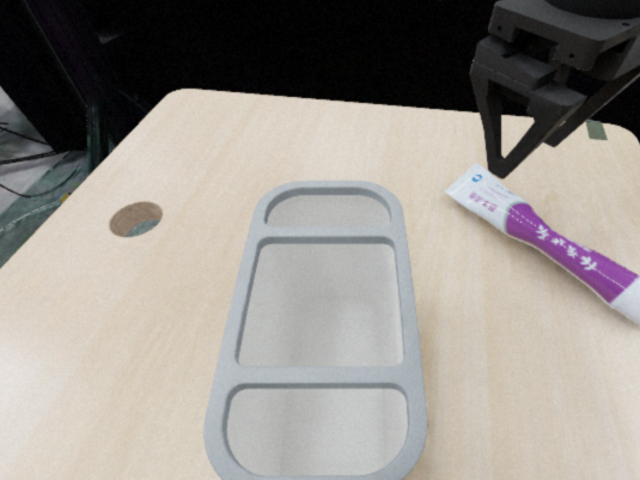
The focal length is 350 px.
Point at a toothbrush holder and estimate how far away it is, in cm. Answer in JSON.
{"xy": [316, 364], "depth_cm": 25.1}
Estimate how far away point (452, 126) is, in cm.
43.3
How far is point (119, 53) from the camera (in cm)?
125.4
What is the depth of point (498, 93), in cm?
23.1
